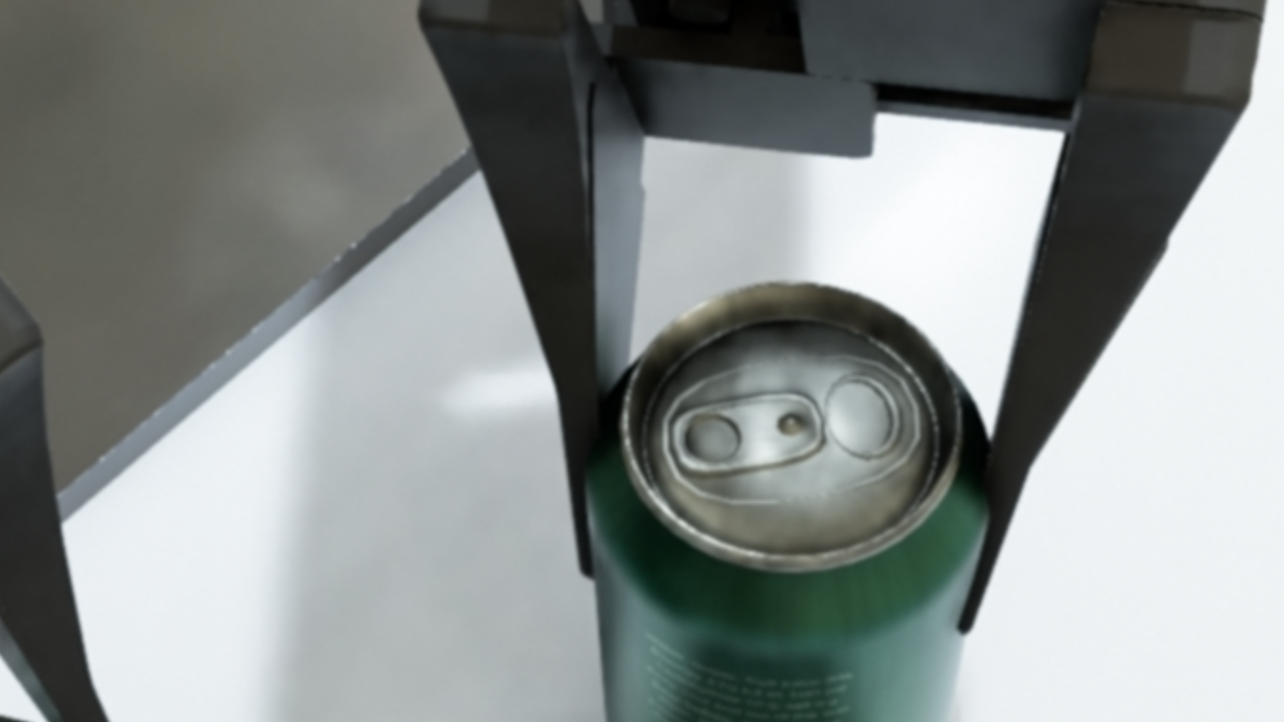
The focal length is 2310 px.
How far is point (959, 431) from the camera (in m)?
0.361
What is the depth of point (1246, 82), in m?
0.297
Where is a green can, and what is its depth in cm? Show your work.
Position in the image: (719, 526)
Edge pixels: (594, 573), (971, 583)
Size in the image = sqrt((971 - 594)^2 + (583 - 573)^2) = 377 px
Real size ≈ 6.1 cm
Depth = focal length * real size / size in the image = 2310 * 6.1 / 377 = 37.4 cm
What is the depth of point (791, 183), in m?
0.552
